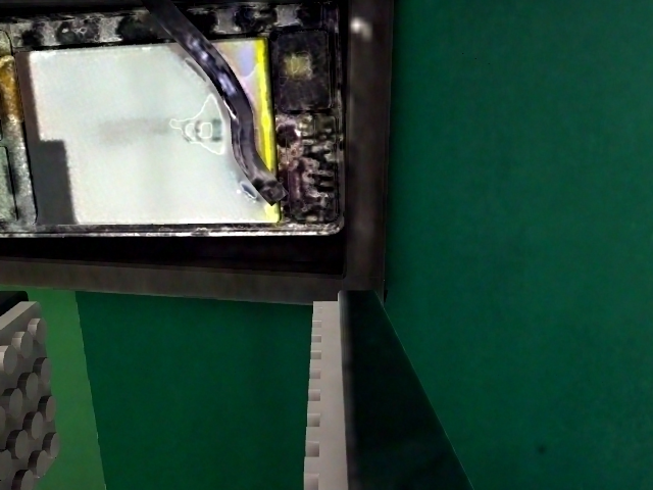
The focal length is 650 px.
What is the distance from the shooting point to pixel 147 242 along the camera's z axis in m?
0.234

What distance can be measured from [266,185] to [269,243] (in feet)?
0.083

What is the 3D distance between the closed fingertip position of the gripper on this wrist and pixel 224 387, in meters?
0.179

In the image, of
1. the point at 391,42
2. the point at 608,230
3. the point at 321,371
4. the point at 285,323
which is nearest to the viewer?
the point at 321,371

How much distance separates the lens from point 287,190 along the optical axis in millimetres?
216

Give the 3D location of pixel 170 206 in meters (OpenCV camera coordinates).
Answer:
(-0.053, -0.013, 0.221)

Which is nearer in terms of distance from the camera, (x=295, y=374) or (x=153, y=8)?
(x=153, y=8)

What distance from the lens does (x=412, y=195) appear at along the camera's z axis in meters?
0.224

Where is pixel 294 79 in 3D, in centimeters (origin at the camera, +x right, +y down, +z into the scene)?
(-1.0, -5.2, 20.4)

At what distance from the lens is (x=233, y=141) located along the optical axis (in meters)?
0.206

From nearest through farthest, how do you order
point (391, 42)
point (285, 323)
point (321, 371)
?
point (321, 371), point (391, 42), point (285, 323)

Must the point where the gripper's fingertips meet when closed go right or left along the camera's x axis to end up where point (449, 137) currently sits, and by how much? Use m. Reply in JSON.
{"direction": "right", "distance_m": 0.059}

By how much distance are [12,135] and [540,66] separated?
0.180 meters

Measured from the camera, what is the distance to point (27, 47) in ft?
0.718

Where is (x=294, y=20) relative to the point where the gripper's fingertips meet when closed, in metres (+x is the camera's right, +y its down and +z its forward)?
(0.008, -0.087, 0.120)

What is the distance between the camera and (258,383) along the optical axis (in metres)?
0.251

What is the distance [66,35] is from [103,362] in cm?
12.6

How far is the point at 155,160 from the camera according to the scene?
21.8 centimetres

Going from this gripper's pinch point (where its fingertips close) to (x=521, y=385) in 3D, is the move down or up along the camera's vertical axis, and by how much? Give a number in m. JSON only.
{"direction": "down", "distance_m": 0.033}

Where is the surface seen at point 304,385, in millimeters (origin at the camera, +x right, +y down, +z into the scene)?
(-8, 54, 248)

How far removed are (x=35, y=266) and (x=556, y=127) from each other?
18.4 centimetres

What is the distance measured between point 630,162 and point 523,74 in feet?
0.147

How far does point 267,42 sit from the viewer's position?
0.202m

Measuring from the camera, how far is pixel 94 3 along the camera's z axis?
0.207m

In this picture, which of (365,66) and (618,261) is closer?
(365,66)

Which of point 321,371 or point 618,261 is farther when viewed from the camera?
point 618,261

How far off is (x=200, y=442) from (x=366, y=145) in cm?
14.2
